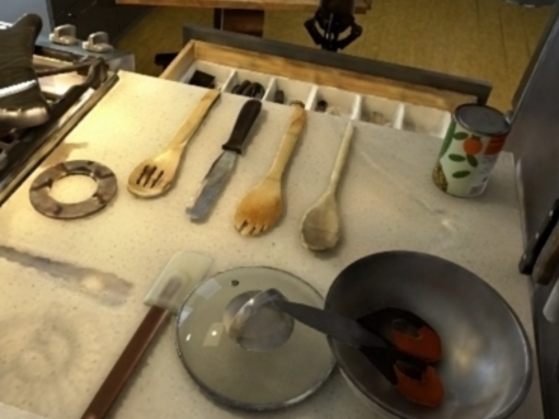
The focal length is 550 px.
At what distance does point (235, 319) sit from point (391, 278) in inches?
7.13

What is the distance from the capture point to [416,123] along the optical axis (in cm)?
118.5

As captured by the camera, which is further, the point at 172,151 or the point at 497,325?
the point at 172,151

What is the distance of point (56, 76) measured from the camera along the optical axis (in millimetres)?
934

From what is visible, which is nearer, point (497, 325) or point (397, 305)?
point (497, 325)

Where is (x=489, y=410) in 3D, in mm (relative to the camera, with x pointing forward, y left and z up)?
(526, -189, -181)

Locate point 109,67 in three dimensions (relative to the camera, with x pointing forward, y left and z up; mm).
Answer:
(926, 293, 245)

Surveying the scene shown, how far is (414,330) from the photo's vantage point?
61.9cm

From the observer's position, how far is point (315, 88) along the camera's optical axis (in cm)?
117.7

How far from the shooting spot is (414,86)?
1.145 m

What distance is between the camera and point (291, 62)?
1.174 m

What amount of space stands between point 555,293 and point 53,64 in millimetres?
831

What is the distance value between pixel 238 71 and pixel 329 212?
0.582 meters

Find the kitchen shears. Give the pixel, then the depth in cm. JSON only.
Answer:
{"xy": [391, 348], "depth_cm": 55.6}

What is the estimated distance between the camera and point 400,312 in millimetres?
591

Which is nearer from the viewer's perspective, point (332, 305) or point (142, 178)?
point (332, 305)

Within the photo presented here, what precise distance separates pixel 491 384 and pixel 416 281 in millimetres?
122

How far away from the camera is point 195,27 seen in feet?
3.905
